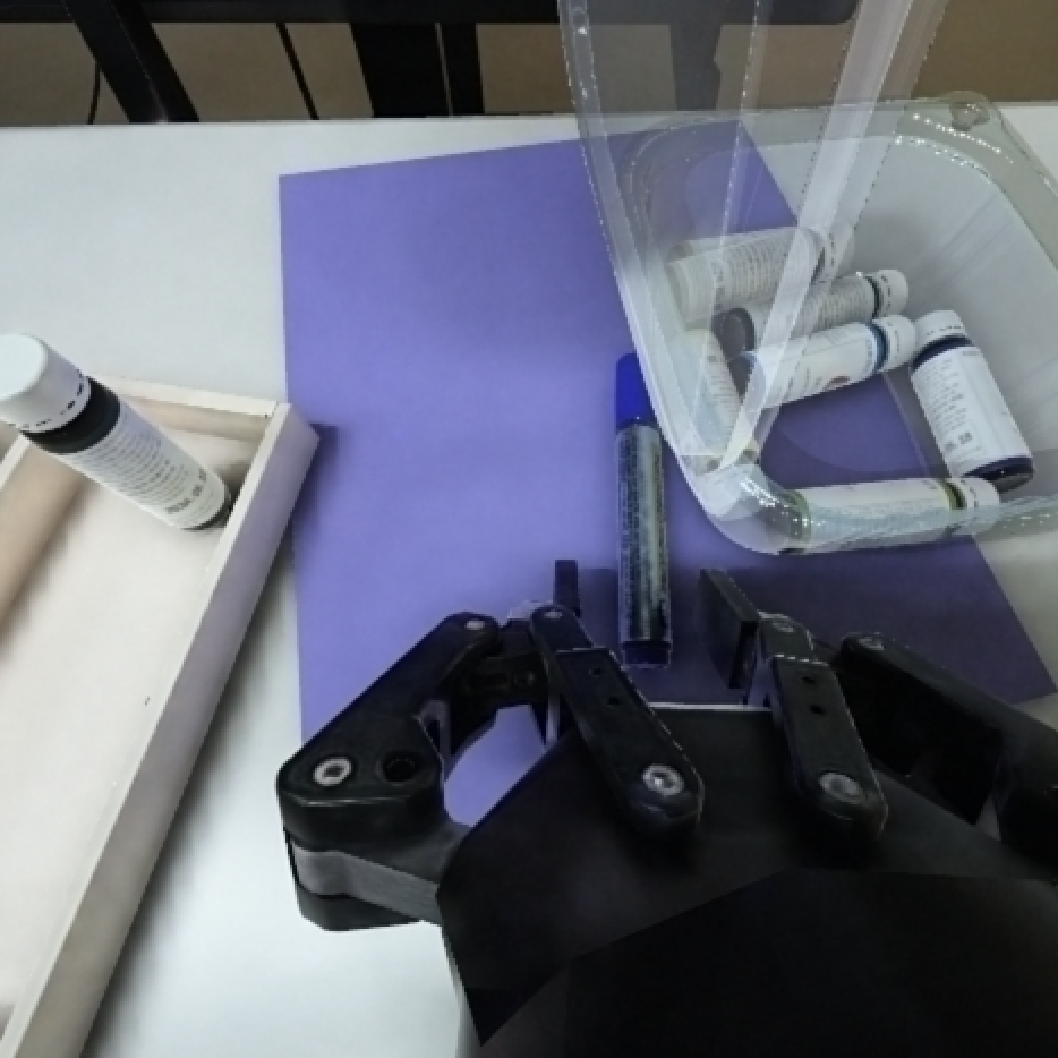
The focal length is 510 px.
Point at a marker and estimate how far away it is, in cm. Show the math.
Position in the image: (646, 522)
Edges: (634, 419), (647, 670)
Apparent size = √((647 - 634)² + (670 - 419)²) = 251 px
Actual size ≈ 9.4 cm
Distance = focal length × actual size / apparent size = 510 × 9.4 / 251 = 19.1 cm
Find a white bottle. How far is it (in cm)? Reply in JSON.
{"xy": [943, 365], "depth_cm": 20.2}
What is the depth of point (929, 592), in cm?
19.3
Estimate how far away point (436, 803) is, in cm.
7.5
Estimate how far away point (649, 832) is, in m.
0.068
